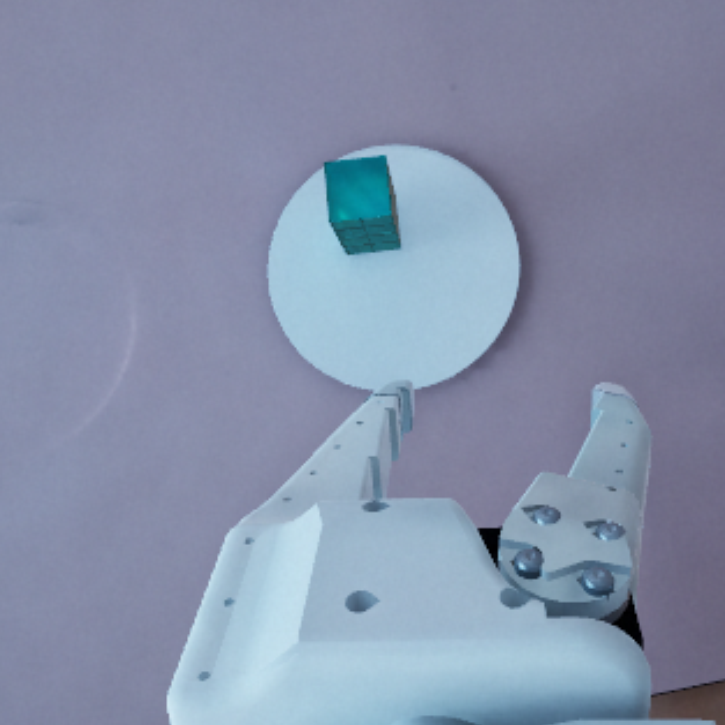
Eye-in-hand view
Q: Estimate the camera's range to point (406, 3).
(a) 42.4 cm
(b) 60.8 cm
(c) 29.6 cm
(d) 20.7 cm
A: (c) 29.6 cm
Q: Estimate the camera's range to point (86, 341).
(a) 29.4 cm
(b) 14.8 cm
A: (a) 29.4 cm
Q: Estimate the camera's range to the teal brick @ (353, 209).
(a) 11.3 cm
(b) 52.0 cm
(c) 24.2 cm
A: (c) 24.2 cm
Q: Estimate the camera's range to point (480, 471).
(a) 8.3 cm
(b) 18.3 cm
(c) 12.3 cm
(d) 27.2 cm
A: (d) 27.2 cm
